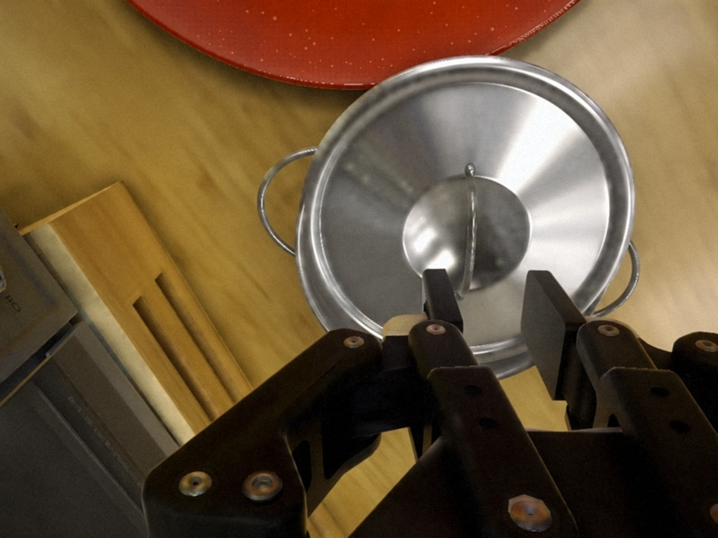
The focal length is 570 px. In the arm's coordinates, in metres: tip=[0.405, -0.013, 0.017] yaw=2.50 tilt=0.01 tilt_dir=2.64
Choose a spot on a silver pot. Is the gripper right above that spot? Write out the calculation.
Silver pot: at (310, 291)
Going straight down, the gripper lands at: (469, 266)
Gap right in the picture ~ -0.058 m
Gap up in the picture ~ -0.018 m
Picture right, in the arm's axes = (cos(yaw), sin(yaw)) = (cos(2.50), sin(2.50)) = (-0.801, 0.598)
Picture up, in the arm's axes = (-sin(yaw), cos(yaw)) = (-0.598, -0.801)
Move = gap right * picture right + gap up * picture up = -0.058 * (-0.801, 0.598) + (-0.018) * (-0.598, -0.801) = (0.057, -0.020) m
New position = tip + move = (0.405, -0.013) + (0.057, -0.020) = (0.462, -0.033) m
Length of the move = sqrt(0.057**2 + (-0.020)**2) = 0.060 m
Lined up (within 0.02 m)? 0.060 >= 0.02, so no
